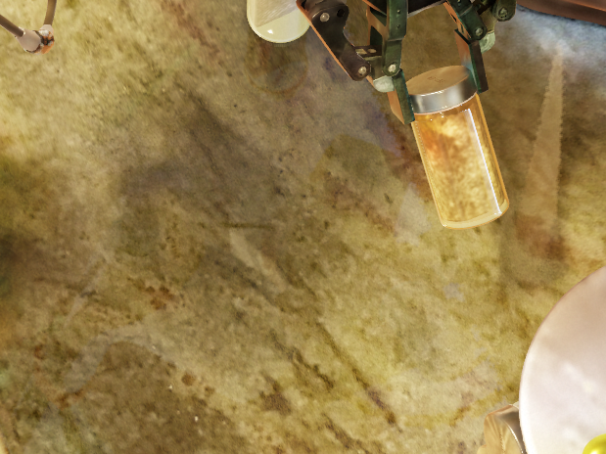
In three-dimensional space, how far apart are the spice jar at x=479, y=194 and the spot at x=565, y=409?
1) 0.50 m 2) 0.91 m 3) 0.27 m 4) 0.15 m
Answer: 3
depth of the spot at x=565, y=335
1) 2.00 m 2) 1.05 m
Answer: 1
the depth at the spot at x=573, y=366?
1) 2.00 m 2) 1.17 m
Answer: 1
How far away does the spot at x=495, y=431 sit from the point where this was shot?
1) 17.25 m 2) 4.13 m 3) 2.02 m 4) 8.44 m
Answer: 3
